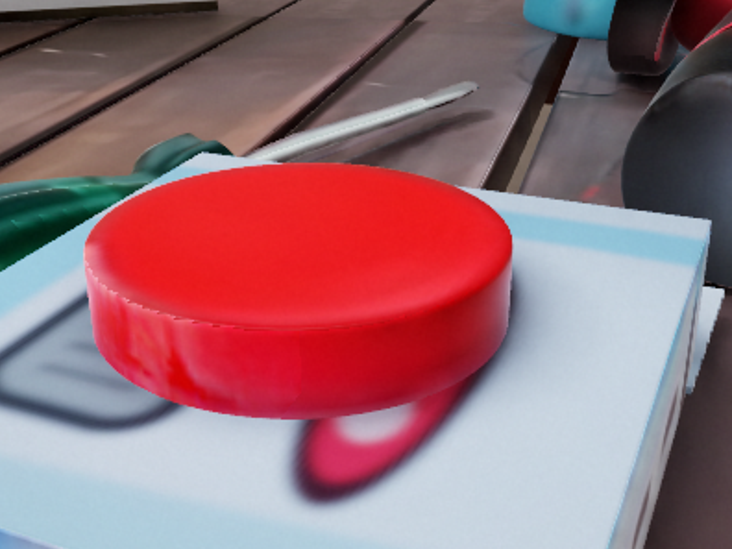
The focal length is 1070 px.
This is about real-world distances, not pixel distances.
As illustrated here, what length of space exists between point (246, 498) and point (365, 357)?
0.069 ft

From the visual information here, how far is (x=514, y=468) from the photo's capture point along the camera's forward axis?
0.11 m

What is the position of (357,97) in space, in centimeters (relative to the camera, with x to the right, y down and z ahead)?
(-0.3, -6.0, 36.2)

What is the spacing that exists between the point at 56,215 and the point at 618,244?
10.4 centimetres

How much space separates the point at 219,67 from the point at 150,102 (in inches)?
1.97

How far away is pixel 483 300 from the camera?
0.13 m

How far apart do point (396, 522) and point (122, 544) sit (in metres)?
0.03

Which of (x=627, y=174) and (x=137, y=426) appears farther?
(x=627, y=174)

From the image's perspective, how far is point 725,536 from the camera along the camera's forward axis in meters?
0.15

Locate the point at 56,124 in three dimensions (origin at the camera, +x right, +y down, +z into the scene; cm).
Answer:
(-9.6, -4.6, 33.7)

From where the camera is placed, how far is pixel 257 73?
393 mm

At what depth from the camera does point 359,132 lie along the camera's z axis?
0.30 metres

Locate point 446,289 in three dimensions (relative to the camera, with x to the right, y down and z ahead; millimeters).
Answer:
(10, 2, 126)

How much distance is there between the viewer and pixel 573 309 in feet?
0.48

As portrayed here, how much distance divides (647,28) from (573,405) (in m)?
0.25

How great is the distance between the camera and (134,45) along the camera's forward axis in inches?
17.19

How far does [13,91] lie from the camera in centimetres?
37.4

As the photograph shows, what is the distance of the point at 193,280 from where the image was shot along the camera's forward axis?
0.13 meters

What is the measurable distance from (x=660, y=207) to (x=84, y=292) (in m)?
0.12
